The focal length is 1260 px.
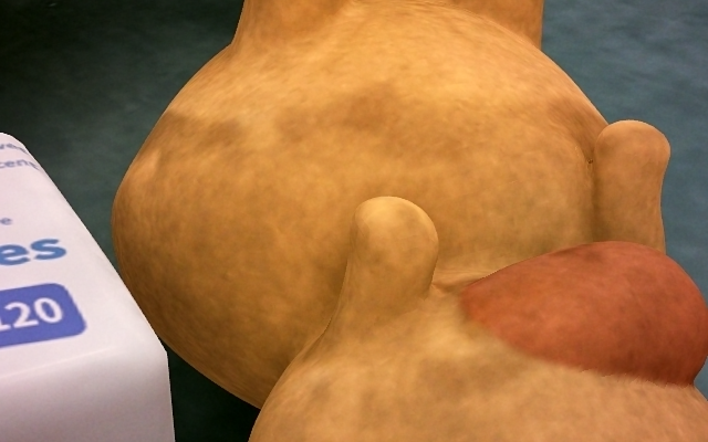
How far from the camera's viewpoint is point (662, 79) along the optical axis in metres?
0.55

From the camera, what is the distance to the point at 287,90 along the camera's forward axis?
33.5 centimetres

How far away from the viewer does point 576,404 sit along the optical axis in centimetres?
26.9

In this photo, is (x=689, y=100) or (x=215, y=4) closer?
(x=689, y=100)

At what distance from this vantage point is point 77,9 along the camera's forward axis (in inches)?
23.26

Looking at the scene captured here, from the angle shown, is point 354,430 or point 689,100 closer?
point 354,430

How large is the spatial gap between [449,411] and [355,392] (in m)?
0.02

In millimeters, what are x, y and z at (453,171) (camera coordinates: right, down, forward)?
(25, -12, 316)

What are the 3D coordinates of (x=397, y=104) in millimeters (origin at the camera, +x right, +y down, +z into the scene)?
(11, -30, 327)

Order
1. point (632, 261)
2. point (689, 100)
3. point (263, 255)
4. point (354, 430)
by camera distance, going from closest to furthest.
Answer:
1. point (354, 430)
2. point (632, 261)
3. point (263, 255)
4. point (689, 100)

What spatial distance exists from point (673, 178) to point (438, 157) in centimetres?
21.0

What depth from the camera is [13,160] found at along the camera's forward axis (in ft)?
1.18

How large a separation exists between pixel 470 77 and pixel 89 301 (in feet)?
0.38

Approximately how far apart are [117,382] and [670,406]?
0.13 m

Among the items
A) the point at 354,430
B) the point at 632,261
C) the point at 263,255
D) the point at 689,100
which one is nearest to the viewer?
the point at 354,430

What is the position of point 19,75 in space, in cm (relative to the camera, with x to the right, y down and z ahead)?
(-14.5, -6.3, 54.7)

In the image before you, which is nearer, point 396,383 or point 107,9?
point 396,383

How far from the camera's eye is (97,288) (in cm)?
31.5

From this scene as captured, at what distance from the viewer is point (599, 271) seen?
0.29 m

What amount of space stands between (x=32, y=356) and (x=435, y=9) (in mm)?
153

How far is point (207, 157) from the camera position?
0.33 m

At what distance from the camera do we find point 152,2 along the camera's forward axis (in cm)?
59.7

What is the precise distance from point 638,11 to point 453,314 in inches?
13.92
